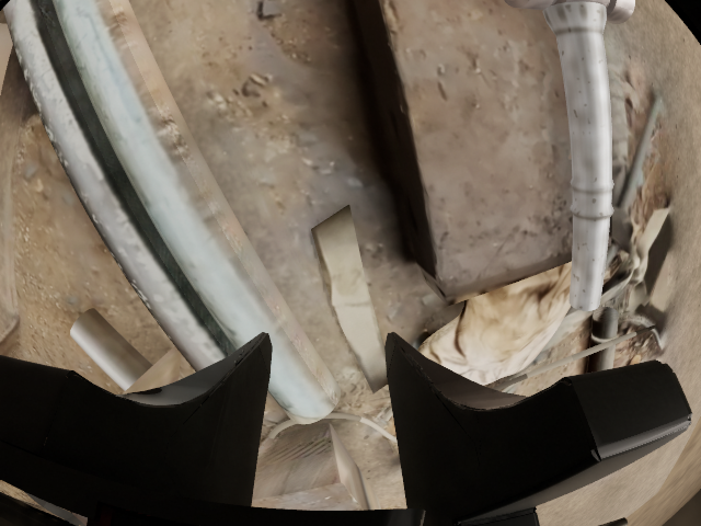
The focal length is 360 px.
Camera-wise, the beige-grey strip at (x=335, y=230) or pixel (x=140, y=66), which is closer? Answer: pixel (x=140, y=66)
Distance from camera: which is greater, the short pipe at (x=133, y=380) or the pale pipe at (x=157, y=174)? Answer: the short pipe
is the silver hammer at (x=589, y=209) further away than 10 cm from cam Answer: yes
